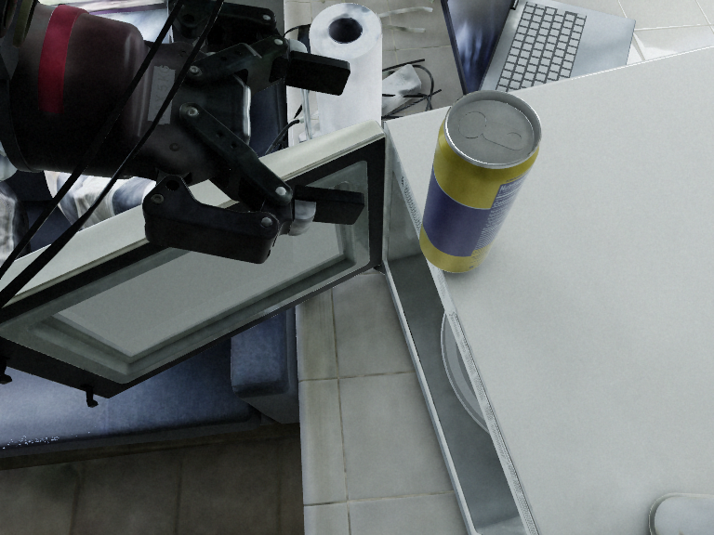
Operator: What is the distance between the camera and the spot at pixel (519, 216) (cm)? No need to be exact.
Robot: 41 centimeters
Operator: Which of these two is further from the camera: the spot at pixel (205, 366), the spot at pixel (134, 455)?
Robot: the spot at pixel (134, 455)
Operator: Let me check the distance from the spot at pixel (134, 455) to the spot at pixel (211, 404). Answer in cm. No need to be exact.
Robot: 57 centimeters
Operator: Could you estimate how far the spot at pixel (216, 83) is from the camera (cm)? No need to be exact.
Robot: 25 centimeters
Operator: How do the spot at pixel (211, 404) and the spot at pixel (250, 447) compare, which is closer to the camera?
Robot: the spot at pixel (211, 404)
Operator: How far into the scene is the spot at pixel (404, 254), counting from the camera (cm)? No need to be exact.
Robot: 67 centimeters
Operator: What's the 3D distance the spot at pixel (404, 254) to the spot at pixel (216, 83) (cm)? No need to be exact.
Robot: 45 centimeters
